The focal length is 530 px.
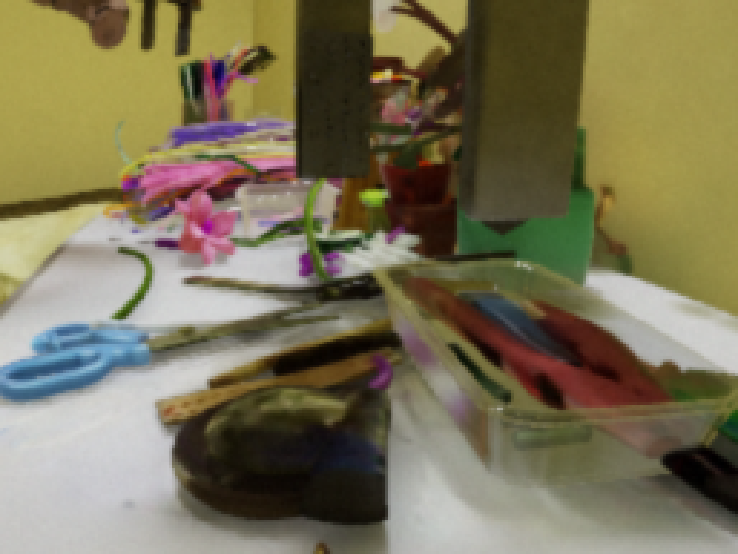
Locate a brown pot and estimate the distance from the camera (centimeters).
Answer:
(420, 190), 47.2 centimeters

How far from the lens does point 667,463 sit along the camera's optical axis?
0.523 feet

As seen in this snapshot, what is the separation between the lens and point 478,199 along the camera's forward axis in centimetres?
9.5

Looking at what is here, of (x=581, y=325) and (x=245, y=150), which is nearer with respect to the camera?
(x=581, y=325)

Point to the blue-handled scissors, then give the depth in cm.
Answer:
(107, 348), 26.2 cm

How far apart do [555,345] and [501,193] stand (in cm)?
16.0

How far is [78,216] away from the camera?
1128 mm

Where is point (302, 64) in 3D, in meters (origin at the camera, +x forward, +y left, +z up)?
(0.163, 0.022, 0.069)

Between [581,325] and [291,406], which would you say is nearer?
[291,406]

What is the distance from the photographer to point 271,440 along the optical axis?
0.560 feet

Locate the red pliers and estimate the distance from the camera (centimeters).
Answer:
[604, 351], 21.3 centimeters

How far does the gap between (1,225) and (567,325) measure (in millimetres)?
1301

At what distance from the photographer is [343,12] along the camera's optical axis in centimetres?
16.5

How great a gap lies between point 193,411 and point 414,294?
0.140m

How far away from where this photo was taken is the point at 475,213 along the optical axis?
0.096 m

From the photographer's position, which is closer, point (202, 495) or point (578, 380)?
point (202, 495)

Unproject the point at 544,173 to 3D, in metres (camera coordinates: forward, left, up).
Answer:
(0.100, -0.034, 0.021)

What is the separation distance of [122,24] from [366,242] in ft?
2.160

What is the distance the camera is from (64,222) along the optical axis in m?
1.119

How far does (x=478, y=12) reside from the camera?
8.7cm
